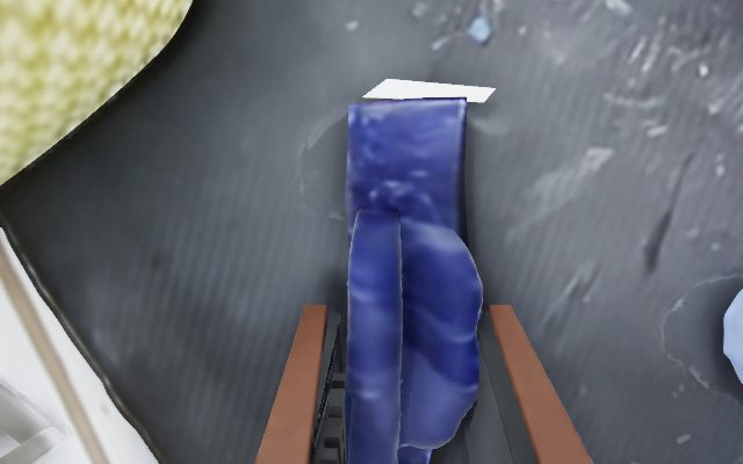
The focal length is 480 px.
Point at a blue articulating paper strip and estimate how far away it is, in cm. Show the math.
Pixel: (389, 327)
Endpoints: (348, 270), (479, 277)
Span in pixels = √((479 - 348)² + (277 - 270)²) = 131 px
Real span ≈ 2.3 cm
Distance from the camera = focal length · real span / span in pixels = 480 · 2.3 / 131 = 8.4 cm
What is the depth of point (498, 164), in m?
0.10
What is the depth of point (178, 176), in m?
0.10
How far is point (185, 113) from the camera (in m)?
0.10
